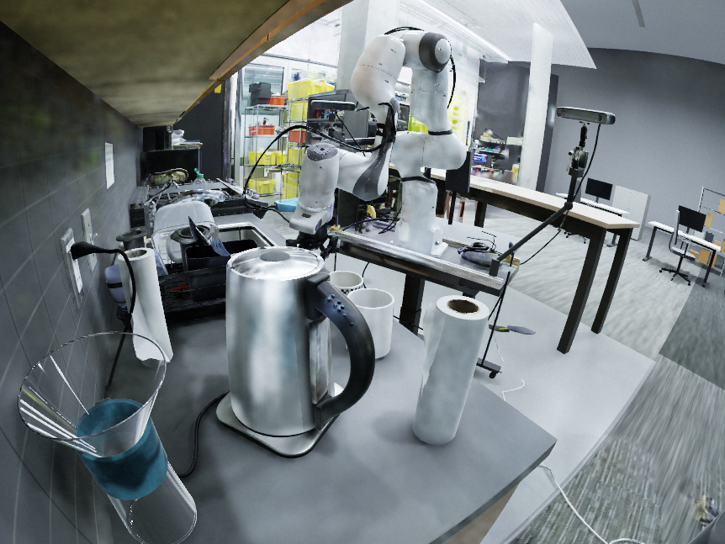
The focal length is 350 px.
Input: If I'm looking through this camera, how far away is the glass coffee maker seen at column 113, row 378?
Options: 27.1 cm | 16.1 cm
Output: 27.1 cm
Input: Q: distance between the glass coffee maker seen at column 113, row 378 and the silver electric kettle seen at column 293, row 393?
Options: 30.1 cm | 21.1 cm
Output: 21.1 cm
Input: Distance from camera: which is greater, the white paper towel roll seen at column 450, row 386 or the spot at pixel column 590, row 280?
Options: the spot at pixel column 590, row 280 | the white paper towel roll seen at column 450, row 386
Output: the spot at pixel column 590, row 280
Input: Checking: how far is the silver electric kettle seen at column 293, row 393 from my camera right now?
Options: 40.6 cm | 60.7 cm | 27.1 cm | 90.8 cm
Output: 40.6 cm
